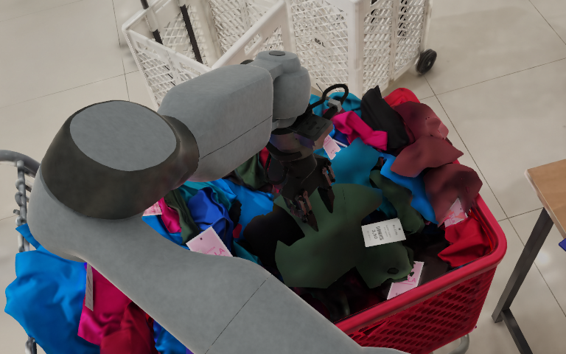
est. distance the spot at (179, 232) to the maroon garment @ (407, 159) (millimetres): 452
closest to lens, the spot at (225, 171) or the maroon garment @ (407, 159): spot at (225, 171)
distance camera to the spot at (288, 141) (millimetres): 822
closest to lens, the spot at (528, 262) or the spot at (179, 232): spot at (179, 232)
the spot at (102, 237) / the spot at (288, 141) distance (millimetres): 402
